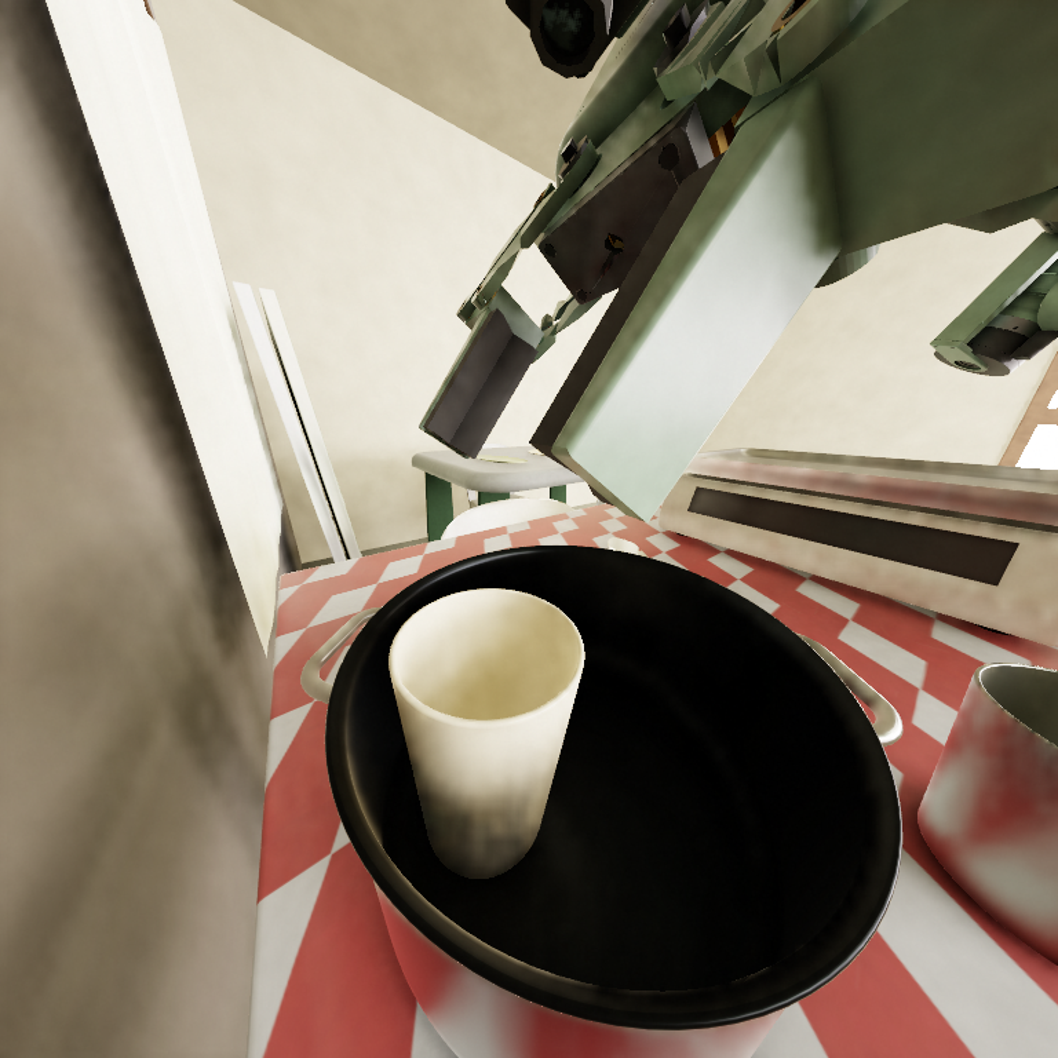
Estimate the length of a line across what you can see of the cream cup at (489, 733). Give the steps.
Real size ≈ 5.3 cm
Edge pixels: (398, 708), (559, 752)
Apparent size = √((559 - 398)² + (752 - 708)²) = 167 px
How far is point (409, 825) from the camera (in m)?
0.132
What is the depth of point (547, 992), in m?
0.046
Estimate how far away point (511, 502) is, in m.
0.652
